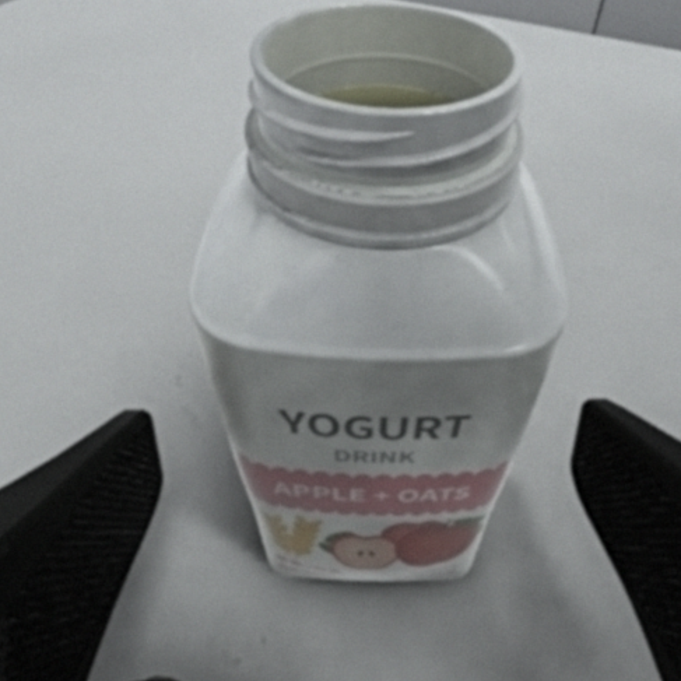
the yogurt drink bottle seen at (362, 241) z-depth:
70 millimetres
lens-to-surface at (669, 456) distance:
91 millimetres
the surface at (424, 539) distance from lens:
118 millimetres
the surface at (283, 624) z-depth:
139 millimetres
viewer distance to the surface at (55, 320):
212 millimetres
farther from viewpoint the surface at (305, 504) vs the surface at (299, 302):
the surface at (305, 504)
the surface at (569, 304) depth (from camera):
209 millimetres
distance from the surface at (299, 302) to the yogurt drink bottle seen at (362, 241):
12 millimetres
